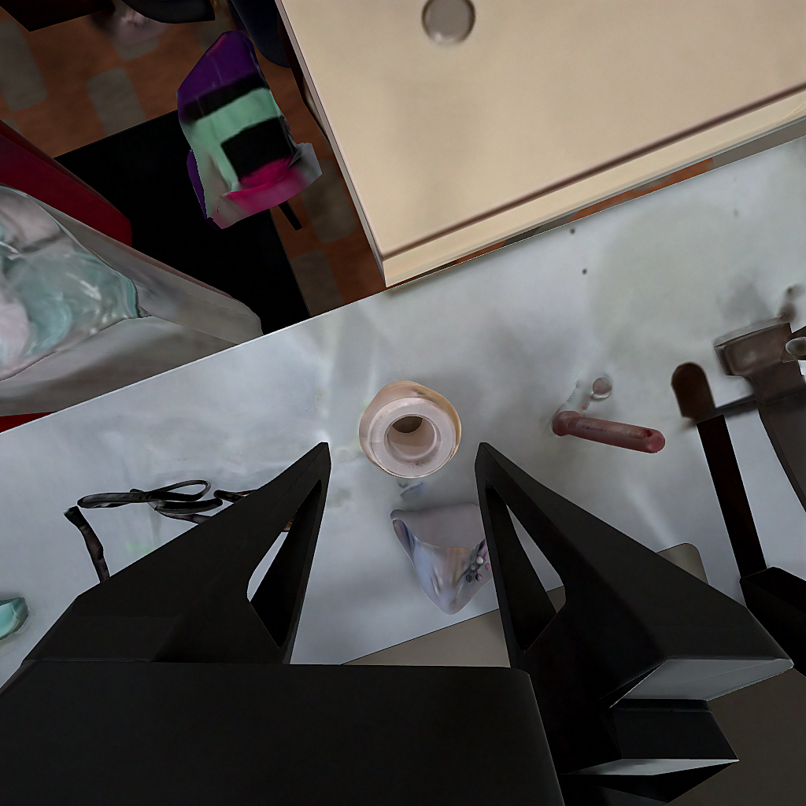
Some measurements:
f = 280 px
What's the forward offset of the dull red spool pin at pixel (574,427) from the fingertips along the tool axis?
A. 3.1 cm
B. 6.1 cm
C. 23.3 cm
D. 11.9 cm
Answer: B. 6.1 cm
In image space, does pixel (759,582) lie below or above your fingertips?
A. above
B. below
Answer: B. below
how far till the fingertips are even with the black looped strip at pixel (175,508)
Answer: 1.6 cm.
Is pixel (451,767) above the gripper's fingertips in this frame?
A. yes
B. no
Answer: B. no
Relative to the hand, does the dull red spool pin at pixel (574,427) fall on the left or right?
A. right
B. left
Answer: A. right
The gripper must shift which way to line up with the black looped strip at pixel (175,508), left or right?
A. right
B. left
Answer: B. left
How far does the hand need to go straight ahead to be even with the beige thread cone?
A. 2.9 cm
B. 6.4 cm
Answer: A. 2.9 cm
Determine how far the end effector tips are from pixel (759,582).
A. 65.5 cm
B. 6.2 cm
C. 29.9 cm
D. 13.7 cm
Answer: C. 29.9 cm
